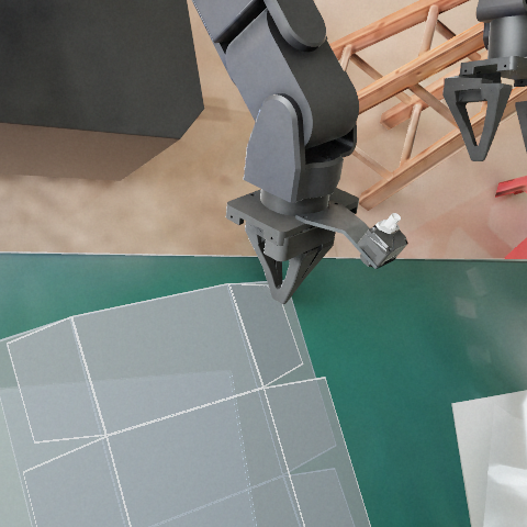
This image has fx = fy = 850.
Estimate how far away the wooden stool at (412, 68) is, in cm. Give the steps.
Real size: about 33.6 cm
Edge pixels: (402, 8), (431, 168)
Apparent size = sqrt((431 - 402)^2 + (168 - 8)^2) = 163 px
Distance from the camera = focal length * real size / apparent size = 850 * 33.6 / 163 = 175.2 cm
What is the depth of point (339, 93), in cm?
65.9
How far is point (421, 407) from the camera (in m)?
0.838
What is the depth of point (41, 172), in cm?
150.2
